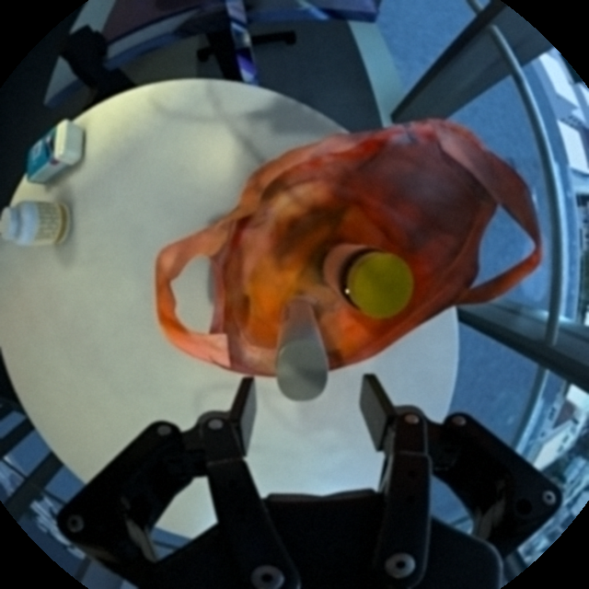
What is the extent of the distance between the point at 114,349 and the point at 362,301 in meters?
0.309

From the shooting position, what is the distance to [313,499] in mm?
50

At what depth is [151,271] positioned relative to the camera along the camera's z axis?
0.797 ft

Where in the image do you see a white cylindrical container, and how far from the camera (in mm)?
(302, 314), 185 mm

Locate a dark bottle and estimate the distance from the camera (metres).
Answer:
(343, 261), 0.165 metres

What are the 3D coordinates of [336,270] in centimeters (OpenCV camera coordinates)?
(3.0, -1.8, 17.7)

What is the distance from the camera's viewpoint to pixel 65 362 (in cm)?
26.6

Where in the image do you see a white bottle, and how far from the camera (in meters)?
[30, 231], 0.159 meters

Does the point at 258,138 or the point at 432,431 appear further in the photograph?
the point at 258,138

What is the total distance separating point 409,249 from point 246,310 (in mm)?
175

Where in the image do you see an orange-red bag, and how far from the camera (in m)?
(325, 187), 0.227 m

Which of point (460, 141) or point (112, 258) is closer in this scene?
point (460, 141)

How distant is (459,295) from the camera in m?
0.137

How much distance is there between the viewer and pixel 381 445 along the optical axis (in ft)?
0.281

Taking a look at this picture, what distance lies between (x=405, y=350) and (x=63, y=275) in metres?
0.463

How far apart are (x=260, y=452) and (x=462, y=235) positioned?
1.136 ft

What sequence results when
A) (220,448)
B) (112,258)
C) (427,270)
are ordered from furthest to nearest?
(112,258)
(427,270)
(220,448)

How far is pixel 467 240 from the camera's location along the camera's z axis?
15.2cm

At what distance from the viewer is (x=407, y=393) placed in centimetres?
27.8

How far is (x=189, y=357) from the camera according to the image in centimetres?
26.3

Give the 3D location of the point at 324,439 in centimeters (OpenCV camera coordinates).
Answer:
(4.0, 19.3, 29.0)
